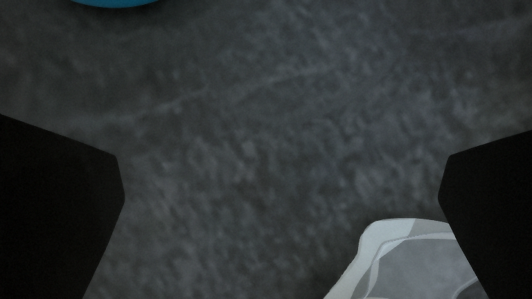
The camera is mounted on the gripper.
- gripper tip distance to point x=214, y=47 (centimeters): 6.2
- point x=207, y=86 left or right of hand: left
- forward gap from the jaw tips along the approach axis to point x=207, y=86 (centimeters): 5.2
- point x=156, y=235 ahead of fingertips along the approach axis (centimeters): 3.2
- sideways move to point x=156, y=235 (centimeters): left by 3.9
